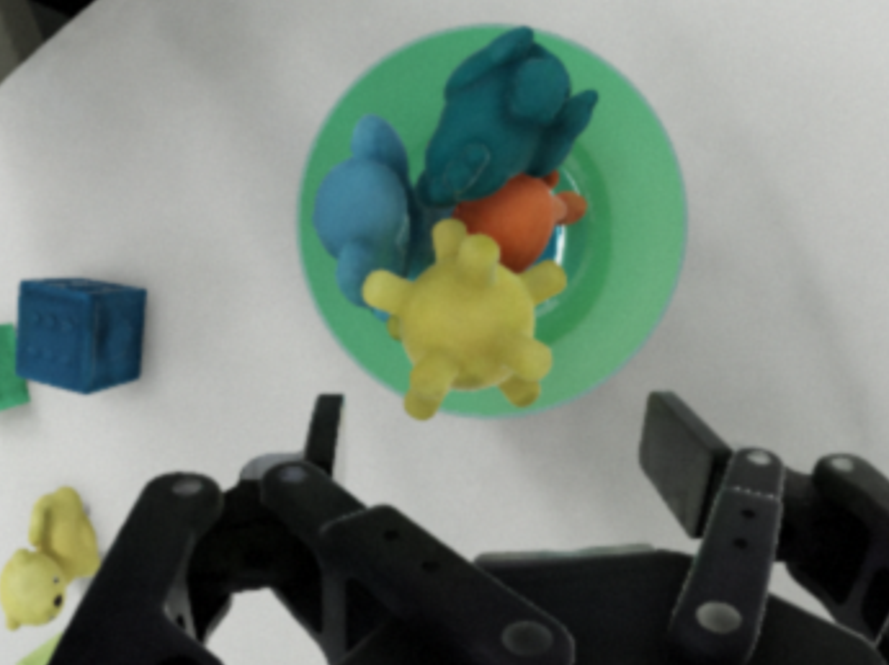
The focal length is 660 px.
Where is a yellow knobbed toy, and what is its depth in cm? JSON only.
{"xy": [452, 336], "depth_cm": 21.2}
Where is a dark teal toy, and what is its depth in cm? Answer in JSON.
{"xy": [514, 96], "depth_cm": 22.0}
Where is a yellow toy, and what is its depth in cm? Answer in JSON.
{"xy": [63, 534], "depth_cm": 36.4}
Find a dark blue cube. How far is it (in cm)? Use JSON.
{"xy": [86, 341], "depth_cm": 32.2}
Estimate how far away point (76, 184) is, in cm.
38.4
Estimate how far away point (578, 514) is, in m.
0.315
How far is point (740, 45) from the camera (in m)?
0.284
